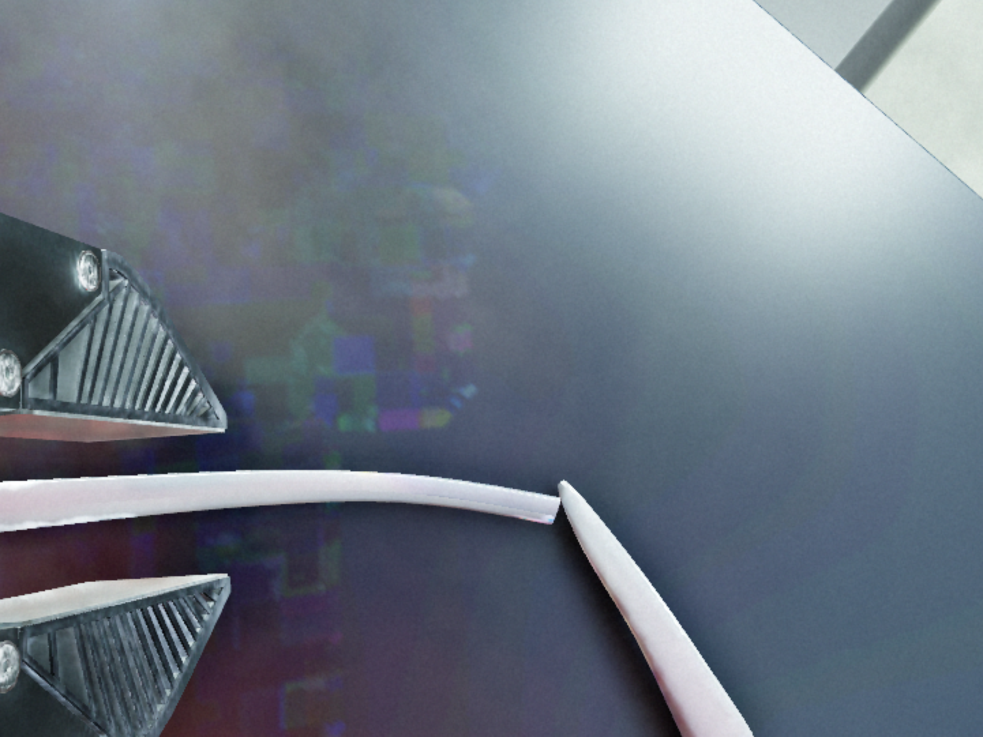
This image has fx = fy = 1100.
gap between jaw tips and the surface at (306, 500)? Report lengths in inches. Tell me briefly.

1.2 inches.

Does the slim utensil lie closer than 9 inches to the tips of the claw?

Yes

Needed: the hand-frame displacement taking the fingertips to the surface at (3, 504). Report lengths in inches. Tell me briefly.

Go 1.3 inches to the left, 0.0 inches up and 0.3 inches forward.

